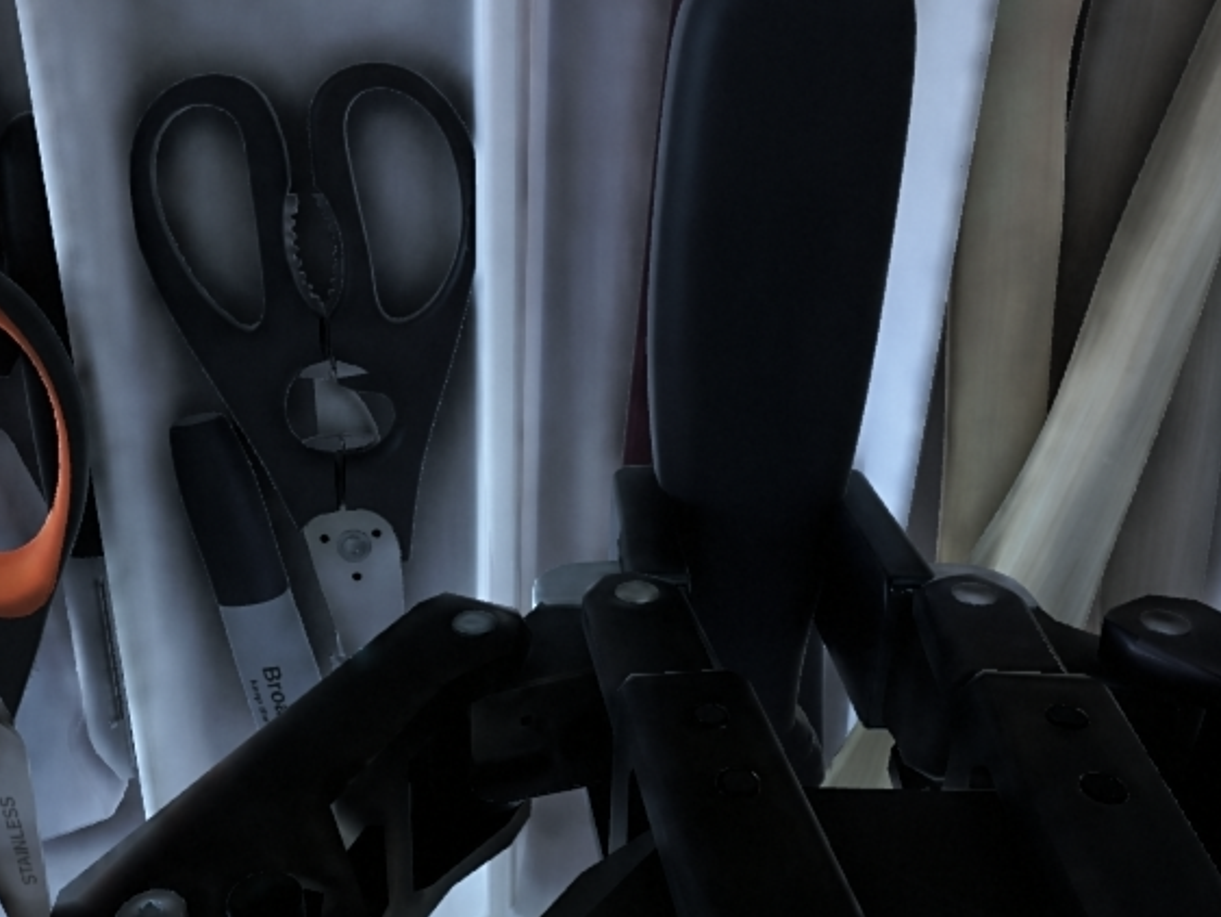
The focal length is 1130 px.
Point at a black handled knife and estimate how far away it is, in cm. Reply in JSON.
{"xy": [828, 135], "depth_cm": 13.2}
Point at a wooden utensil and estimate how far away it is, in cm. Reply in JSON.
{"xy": [1091, 413], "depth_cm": 26.0}
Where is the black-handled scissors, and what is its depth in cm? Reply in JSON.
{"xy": [366, 581], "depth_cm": 30.6}
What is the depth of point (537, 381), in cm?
28.4
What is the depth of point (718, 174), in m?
0.134
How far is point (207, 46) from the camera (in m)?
0.266
